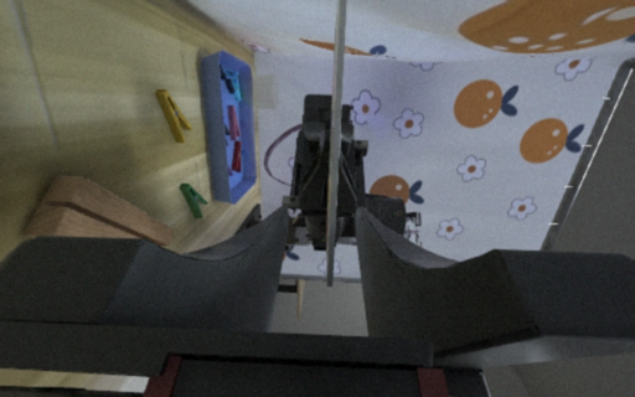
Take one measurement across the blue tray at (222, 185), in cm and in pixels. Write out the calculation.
True size ≈ 28.1 cm
Opposite edges: (224, 49), (240, 199)
Size in pixels = sqrt((240 - 224)^2 + (199 - 49)^2) = 151 px
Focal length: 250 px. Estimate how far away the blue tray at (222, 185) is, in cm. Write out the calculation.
Depth = focal length * true size / size in pixels = 250 * 28.1 / 151 = 46.5 cm
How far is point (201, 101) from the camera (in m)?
0.423
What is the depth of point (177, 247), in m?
0.376
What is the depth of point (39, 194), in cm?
19.0
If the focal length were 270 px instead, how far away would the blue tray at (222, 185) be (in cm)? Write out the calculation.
Depth = focal length * true size / size in pixels = 270 * 28.1 / 151 = 50.2 cm
